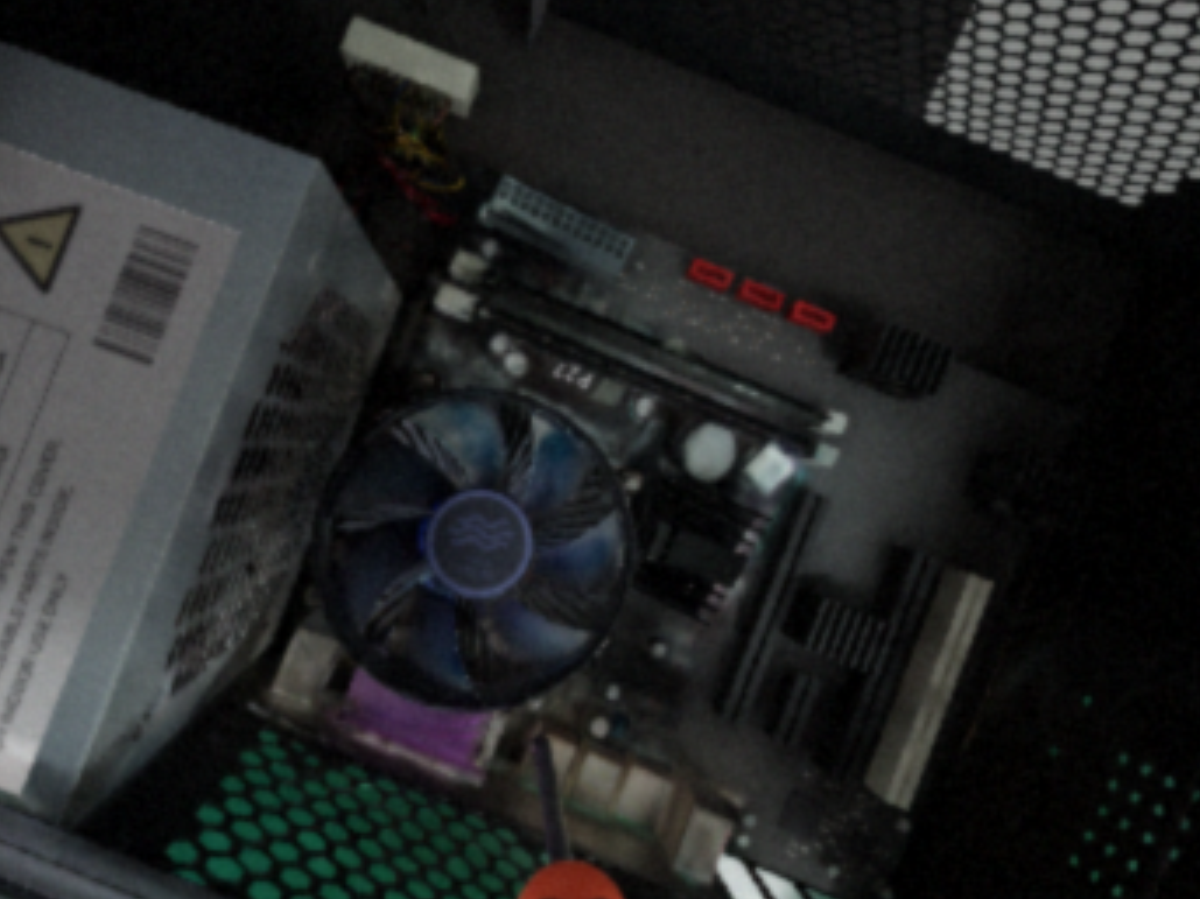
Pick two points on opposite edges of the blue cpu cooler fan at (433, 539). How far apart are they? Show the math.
Real span ≈ 9.7 cm
Opposite edges: (315, 512), (630, 584)
Span in pixels = √((630 − 315)² + (584 − 512)²) = 323 px
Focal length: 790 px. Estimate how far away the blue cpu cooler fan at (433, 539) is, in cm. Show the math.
Depth = focal length × real span ÷ span in pixels = 790 × 9.7 ÷ 323 = 23.7 cm
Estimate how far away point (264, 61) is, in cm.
30.8
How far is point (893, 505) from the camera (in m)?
0.292
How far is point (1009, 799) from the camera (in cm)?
27.0
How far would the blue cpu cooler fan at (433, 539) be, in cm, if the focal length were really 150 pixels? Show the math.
Depth = focal length × real span ÷ span in pixels = 150 × 9.7 ÷ 323 = 4.5 cm
